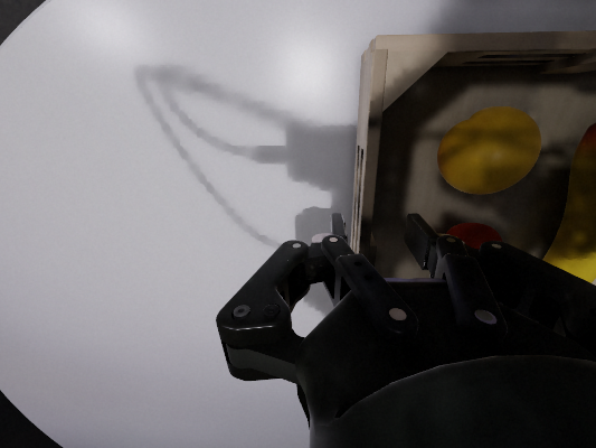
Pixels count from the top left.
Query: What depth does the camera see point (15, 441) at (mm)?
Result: Somewhere near 726 mm.
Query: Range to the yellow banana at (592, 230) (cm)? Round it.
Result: It's 18 cm away.
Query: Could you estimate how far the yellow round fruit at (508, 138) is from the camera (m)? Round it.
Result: The depth is 0.14 m.
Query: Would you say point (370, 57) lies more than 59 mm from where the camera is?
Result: Yes
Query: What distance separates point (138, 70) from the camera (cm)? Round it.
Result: I'd say 20 cm.
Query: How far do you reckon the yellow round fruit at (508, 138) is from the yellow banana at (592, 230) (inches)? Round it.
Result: Best guess: 5 in.
